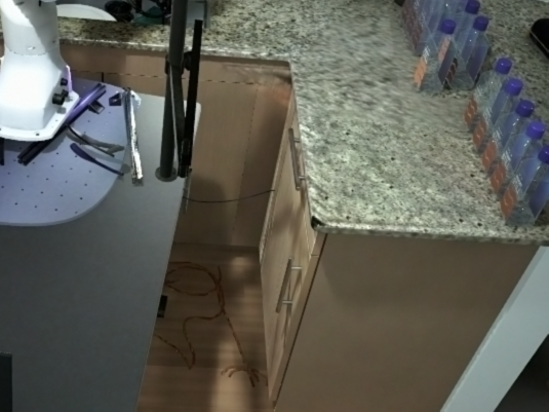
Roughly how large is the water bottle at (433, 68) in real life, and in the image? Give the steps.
Actual size ~ 15.3 cm
Opposite edges: (425, 92), (445, 34)
Apparent size = sqrt((445 - 425)**2 + (92 - 34)**2) = 61 px
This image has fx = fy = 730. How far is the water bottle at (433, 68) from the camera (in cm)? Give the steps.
Depth = focal length * actual size / apparent size = 730 * 15.3 / 61 = 183.1 cm
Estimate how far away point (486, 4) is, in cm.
189.6
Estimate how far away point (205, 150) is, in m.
2.074
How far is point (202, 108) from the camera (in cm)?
197.0
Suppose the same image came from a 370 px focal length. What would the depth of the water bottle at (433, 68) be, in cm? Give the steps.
Depth = focal length * actual size / apparent size = 370 * 15.3 / 61 = 92.8 cm
